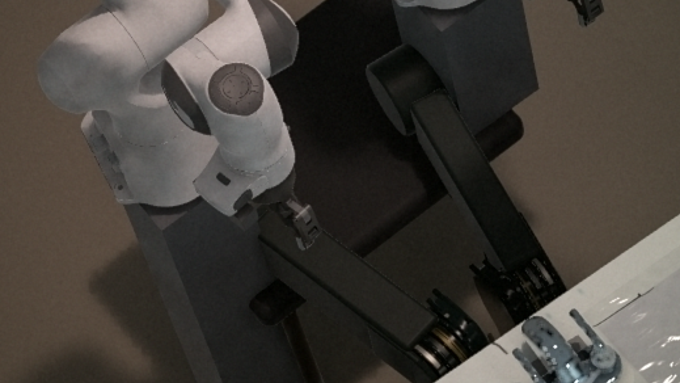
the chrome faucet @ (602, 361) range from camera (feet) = 15.0
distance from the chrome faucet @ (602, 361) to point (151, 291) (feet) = 4.1
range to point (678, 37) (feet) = 18.7
